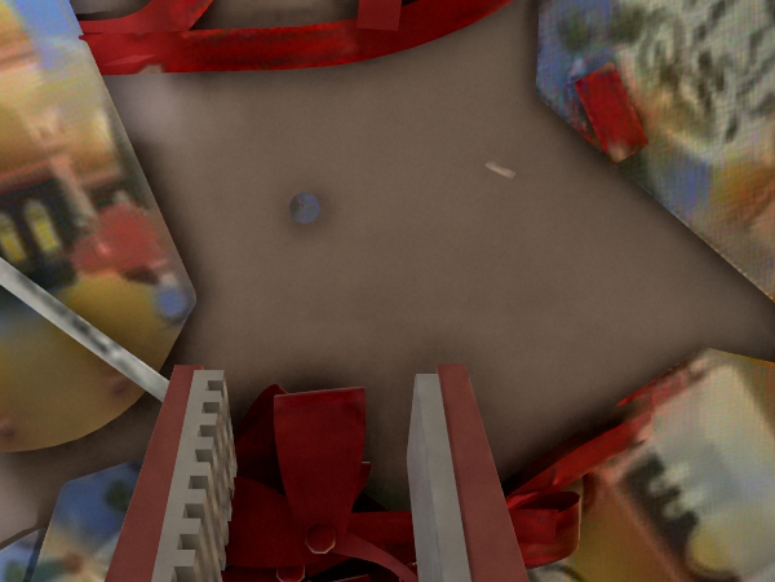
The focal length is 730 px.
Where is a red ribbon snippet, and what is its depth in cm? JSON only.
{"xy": [593, 89], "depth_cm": 11.2}
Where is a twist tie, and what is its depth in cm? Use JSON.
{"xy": [31, 296], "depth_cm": 11.7}
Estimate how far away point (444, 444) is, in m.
0.089
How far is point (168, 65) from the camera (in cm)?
11.4
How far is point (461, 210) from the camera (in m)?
0.122
